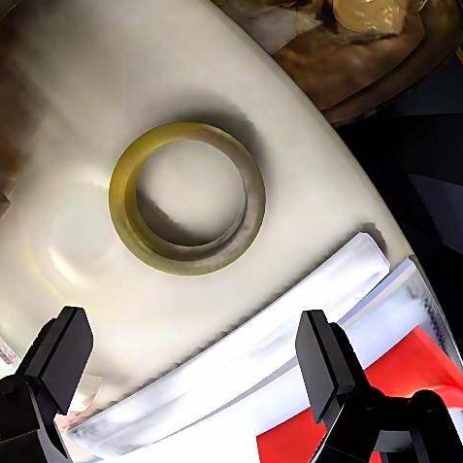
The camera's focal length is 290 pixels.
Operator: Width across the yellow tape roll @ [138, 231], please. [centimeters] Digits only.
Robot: 9.0
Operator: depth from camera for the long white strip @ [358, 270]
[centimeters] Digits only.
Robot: 18.1
